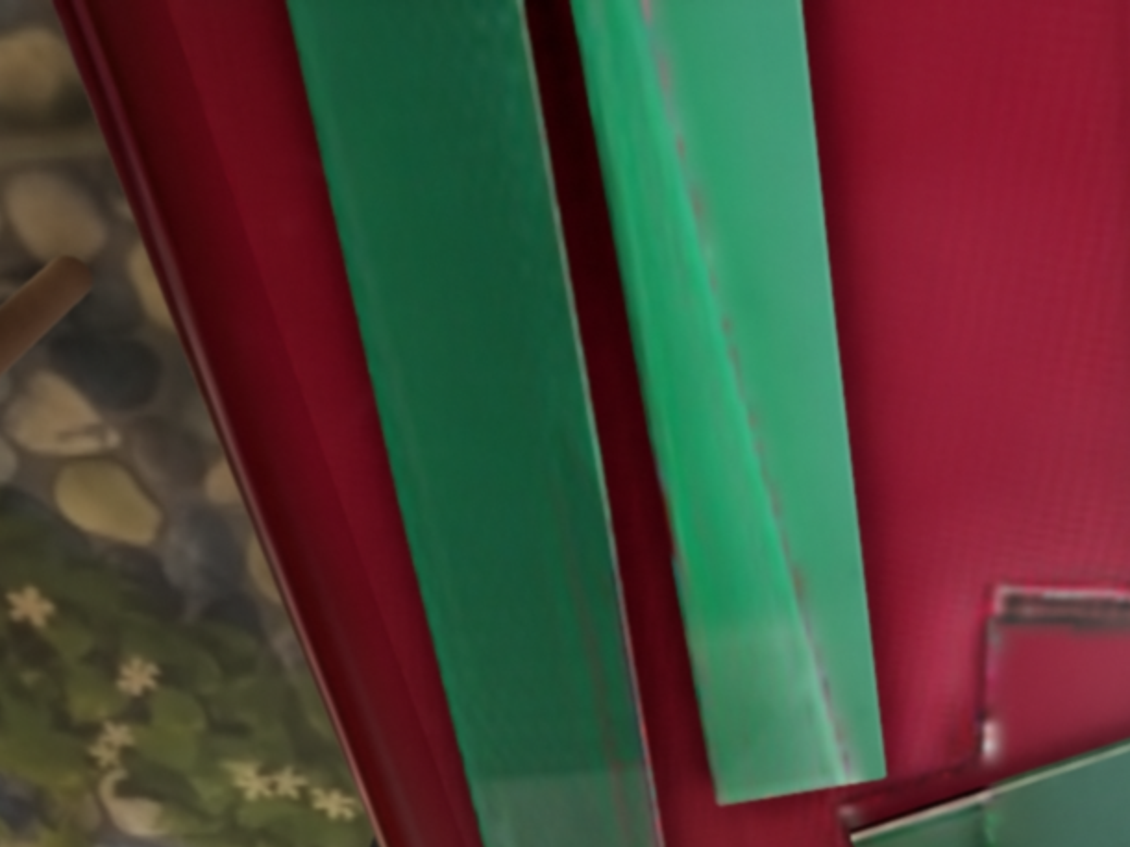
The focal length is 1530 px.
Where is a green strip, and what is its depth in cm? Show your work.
Position in the image: (439, 232)
Edges: (388, 459), (595, 424)
Apparent size = √((595 − 388)² + (459 − 424)²) = 210 px
True size ≈ 1.7 cm
Depth = focal length × true size ÷ apparent size = 1530 × 1.7 ÷ 210 = 12.4 cm
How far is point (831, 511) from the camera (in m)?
0.12
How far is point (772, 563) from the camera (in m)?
0.13
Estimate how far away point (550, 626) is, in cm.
13.1
